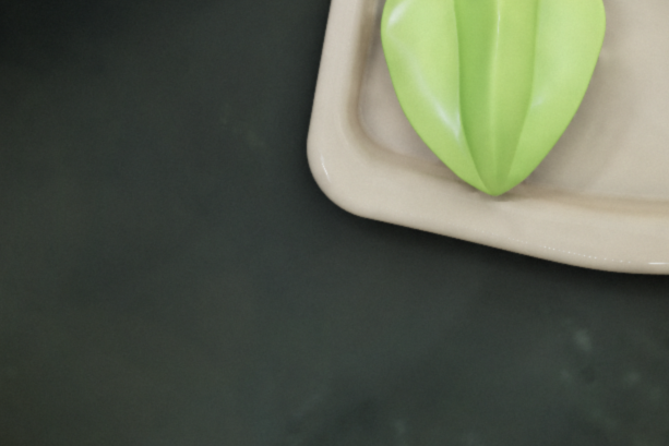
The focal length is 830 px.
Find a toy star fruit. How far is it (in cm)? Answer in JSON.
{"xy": [451, 65], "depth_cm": 18.6}
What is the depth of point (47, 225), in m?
0.21
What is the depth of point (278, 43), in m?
0.23
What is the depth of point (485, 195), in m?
0.19
